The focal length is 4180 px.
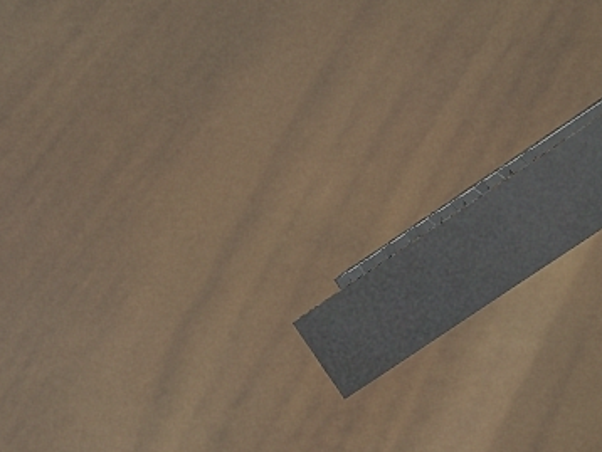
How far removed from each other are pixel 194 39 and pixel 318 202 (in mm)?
73

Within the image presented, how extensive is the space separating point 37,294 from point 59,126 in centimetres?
6.3

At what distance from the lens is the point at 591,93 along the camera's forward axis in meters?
0.893

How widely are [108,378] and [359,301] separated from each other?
0.269 metres

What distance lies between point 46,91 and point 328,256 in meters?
0.093

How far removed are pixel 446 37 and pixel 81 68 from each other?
0.263 feet

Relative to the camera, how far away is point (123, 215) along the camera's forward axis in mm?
868

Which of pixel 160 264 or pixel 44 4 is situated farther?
pixel 44 4

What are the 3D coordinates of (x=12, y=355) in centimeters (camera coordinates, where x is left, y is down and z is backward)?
(5.7, 2.6, -82.9)

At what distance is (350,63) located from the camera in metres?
0.910

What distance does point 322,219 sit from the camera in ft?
2.824

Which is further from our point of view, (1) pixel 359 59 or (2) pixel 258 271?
(1) pixel 359 59

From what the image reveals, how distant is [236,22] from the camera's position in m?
0.928

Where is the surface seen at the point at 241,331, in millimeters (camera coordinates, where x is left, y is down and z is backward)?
(12, 21, -830)

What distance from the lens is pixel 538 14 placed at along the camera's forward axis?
921 mm

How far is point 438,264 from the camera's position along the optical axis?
55.4 cm

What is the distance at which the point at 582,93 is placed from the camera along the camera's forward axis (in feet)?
2.930

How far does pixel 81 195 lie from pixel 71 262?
25 millimetres

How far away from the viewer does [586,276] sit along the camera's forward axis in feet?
2.745

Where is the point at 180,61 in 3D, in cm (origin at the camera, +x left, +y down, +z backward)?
(2.6, -3.6, -91.7)
